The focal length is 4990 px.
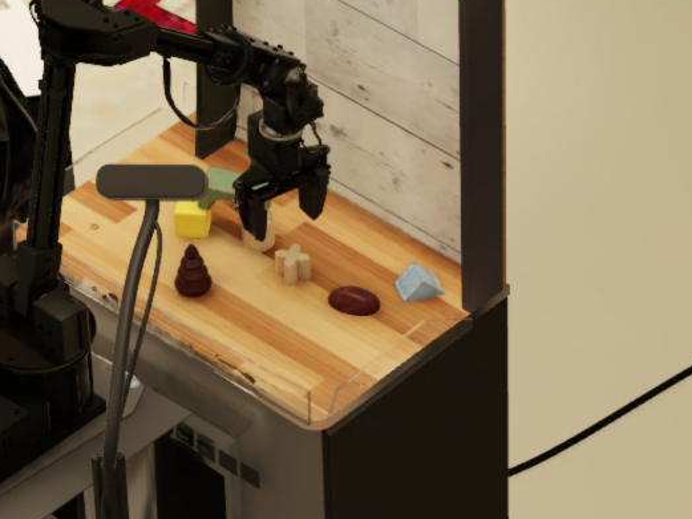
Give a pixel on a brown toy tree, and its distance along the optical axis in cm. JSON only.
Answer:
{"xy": [190, 283], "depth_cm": 450.2}

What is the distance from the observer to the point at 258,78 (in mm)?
4358

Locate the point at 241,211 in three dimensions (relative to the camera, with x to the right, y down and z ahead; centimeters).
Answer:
(-9.4, -4.3, 445.2)

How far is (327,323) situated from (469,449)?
0.673 feet

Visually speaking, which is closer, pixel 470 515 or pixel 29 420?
pixel 29 420

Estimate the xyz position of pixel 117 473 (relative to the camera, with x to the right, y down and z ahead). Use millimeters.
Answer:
(-184, 173, 4030)

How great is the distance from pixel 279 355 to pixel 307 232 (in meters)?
0.173

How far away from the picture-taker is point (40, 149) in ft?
13.789

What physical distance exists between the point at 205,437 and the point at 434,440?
209 mm

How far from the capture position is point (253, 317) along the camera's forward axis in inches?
176.70

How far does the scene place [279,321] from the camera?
4483mm

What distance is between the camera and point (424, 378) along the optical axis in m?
4.475

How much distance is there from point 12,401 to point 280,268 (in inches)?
13.82

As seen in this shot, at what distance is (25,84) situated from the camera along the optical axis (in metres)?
4.840

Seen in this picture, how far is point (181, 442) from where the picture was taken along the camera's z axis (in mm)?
4554

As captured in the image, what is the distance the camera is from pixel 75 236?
458.3 centimetres
